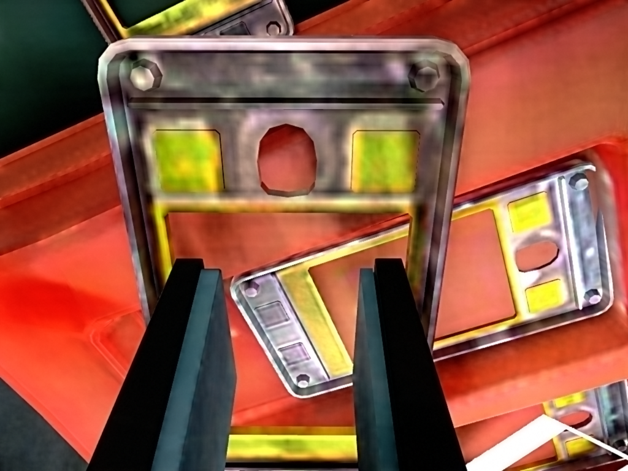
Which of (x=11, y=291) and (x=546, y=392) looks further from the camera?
(x=546, y=392)

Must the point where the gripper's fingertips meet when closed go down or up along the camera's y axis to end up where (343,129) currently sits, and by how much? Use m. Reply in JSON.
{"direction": "up", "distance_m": 0.031}

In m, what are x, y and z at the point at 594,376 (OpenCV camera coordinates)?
(0.076, 0.038, 0.142)

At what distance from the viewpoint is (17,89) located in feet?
0.506

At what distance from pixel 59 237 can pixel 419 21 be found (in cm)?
9.2

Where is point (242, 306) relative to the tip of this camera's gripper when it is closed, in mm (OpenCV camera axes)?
(-15, 3, 48)

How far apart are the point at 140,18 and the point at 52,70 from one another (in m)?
0.031

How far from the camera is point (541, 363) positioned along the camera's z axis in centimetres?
14.4

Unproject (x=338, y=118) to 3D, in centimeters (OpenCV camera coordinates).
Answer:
(0.3, -1.6, 7.3)

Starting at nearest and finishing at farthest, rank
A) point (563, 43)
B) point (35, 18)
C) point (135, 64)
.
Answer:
point (135, 64)
point (563, 43)
point (35, 18)

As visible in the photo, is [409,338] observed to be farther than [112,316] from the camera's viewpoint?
No

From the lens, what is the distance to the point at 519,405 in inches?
5.81

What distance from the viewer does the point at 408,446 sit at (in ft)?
0.189

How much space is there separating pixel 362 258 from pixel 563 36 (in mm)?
68

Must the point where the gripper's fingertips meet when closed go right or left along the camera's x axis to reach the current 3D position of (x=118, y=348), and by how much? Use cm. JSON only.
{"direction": "left", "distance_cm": 4.7}

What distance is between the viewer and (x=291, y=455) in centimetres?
10.7

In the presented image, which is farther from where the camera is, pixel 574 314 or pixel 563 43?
pixel 574 314

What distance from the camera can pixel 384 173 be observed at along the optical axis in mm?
77

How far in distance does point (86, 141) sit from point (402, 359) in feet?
0.386

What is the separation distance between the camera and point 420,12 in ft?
0.382

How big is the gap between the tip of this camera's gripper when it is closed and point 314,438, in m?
0.028

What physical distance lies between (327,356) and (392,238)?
0.044 meters

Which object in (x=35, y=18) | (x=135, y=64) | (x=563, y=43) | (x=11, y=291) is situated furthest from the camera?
(x=35, y=18)

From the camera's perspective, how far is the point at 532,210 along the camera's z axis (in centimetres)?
12.9

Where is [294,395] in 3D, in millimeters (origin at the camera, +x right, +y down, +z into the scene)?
(-6, 48, 158)

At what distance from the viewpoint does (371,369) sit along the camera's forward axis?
0.067 meters

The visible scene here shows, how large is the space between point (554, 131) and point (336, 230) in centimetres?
4.8
